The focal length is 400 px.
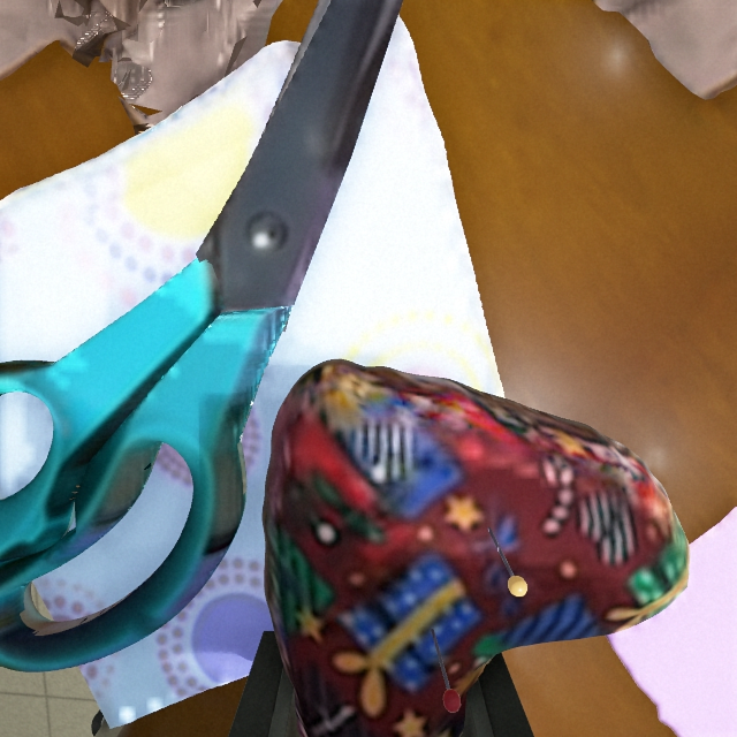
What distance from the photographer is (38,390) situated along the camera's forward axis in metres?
0.09

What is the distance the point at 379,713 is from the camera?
7.6 cm

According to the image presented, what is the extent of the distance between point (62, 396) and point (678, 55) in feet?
0.58

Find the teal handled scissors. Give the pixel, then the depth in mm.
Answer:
[103,422], 92 mm

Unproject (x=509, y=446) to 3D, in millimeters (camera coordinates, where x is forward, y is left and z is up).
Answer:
(76, -27, -15)

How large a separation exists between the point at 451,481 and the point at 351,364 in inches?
1.30

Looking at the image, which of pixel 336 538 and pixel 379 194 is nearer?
pixel 336 538

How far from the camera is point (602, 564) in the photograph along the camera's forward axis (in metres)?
0.07

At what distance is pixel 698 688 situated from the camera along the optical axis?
0.415 ft

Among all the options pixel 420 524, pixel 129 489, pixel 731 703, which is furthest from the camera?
pixel 731 703

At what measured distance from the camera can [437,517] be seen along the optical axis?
0.238ft

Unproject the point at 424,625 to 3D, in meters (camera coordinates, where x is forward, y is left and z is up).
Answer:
(0.074, -0.010, -0.048)

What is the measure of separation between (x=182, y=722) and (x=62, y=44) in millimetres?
339

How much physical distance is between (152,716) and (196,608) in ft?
0.68

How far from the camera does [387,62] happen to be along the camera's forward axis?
9.2cm

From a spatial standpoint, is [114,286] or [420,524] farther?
[114,286]

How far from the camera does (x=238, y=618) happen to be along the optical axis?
112 mm

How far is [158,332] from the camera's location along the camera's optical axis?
92 millimetres
